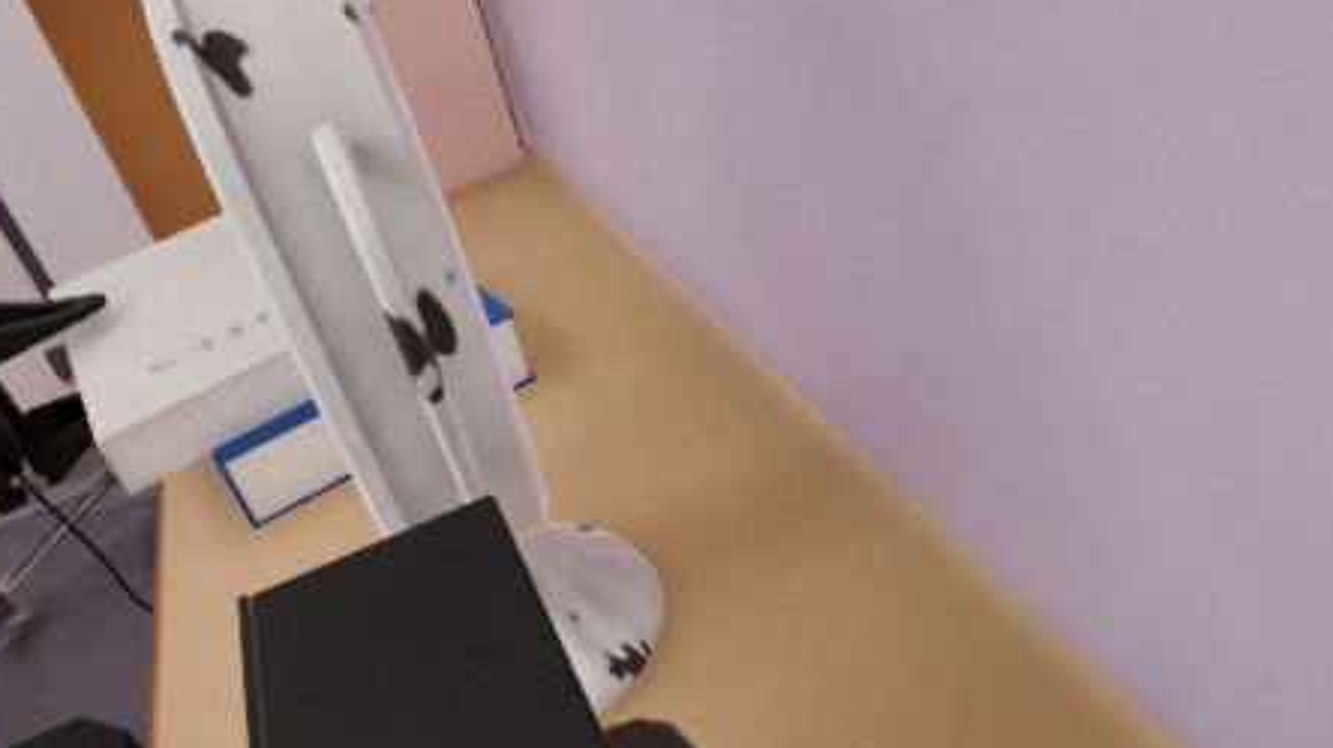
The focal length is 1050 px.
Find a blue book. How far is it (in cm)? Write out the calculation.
Position in the image: (283, 452)
Edge pixels: (261, 424), (301, 504)
Span in pixels = sqrt((301 - 261)^2 + (504 - 424)^2) = 89 px
Real span ≈ 4.5 cm
Depth = focal length * real span / span in pixels = 1050 * 4.5 / 89 = 53.1 cm
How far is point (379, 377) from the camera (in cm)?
24.7
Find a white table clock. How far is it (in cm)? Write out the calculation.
Position in the image: (370, 295)
Edge pixels: (249, 264), (434, 174)
Span in pixels = sqrt((434 - 249)^2 + (264 - 174)^2) = 206 px
Real span ≈ 4.5 cm
Depth = focal length * real span / span in pixels = 1050 * 4.5 / 206 = 22.9 cm
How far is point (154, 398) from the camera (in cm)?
48.9
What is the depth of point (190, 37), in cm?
22.1
